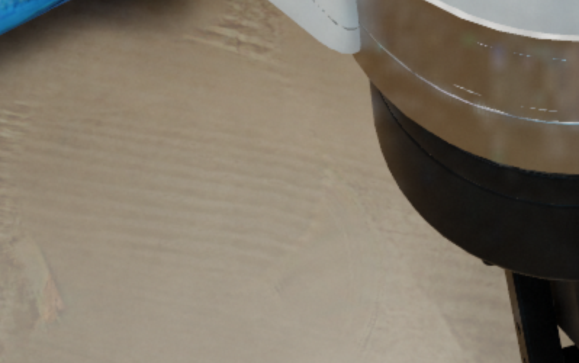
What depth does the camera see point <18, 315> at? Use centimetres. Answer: 92.4 cm.
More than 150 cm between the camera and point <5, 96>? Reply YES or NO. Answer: NO.
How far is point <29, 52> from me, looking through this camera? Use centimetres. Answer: 95.7 cm.
